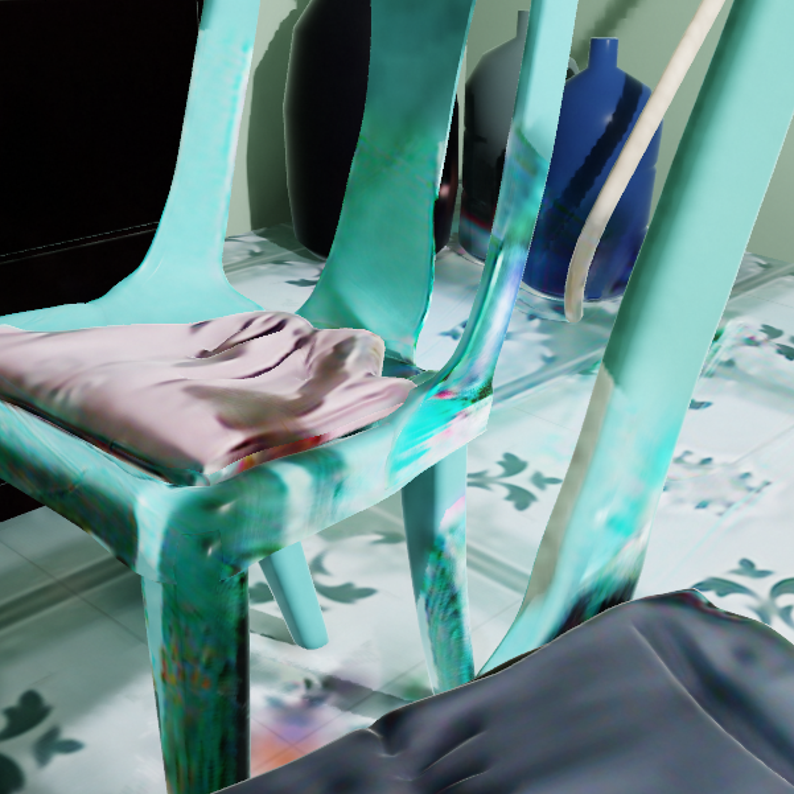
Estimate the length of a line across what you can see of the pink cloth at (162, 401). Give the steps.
Actual size ≈ 26.7 cm
Edge pixels: (22, 409), (410, 389)
Apparent size = √((410 − 22)² + (409 − 389)²) = 389 px
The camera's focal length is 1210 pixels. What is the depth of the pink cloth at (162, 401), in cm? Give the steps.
Depth = focal length × actual size ÷ apparent size = 1210 × 26.7 ÷ 389 = 83.1 cm
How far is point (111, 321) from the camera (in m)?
1.03
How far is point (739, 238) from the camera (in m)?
0.55
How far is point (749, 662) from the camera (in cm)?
46.0
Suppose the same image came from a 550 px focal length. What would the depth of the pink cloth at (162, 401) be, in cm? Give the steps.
Depth = focal length × actual size ÷ apparent size = 550 × 26.7 ÷ 389 = 37.8 cm
